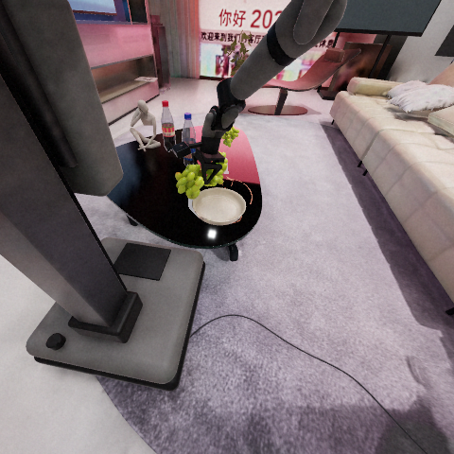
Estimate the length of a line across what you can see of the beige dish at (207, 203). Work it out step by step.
Real size ~ 19.8 cm
Edge pixels: (192, 206), (245, 206)
Apparent size = 245 - 192 = 53 px
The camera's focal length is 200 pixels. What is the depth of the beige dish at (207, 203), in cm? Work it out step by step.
Depth = focal length * real size / apparent size = 200 * 19.8 / 53 = 74.7 cm
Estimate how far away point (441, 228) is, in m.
0.957
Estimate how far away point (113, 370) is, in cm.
57.5
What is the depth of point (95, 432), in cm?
60.7
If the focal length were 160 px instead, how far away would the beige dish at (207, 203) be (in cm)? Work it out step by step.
Depth = focal length * real size / apparent size = 160 * 19.8 / 53 = 59.8 cm
